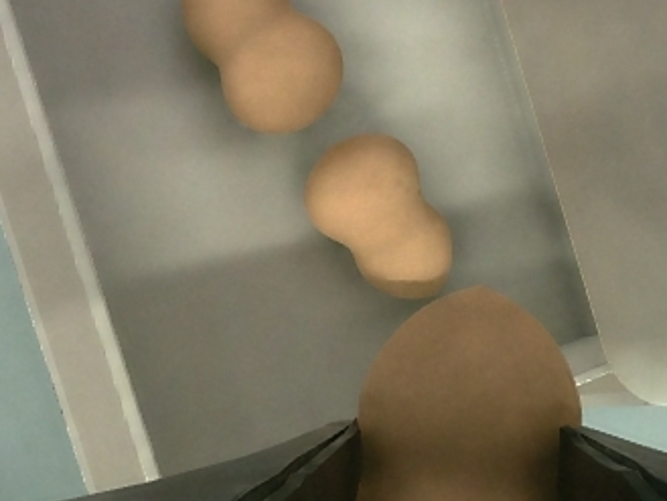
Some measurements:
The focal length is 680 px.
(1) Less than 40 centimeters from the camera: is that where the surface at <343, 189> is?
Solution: Yes.
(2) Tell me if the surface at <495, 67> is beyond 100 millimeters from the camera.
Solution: Yes.
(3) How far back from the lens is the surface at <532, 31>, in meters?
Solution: About 0.191 meters.
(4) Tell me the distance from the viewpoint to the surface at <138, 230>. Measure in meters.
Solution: About 0.220 meters.
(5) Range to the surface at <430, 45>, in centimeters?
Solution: About 27.2 centimeters.
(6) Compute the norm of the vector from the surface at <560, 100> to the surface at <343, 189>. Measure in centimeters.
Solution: About 6.7 centimeters.
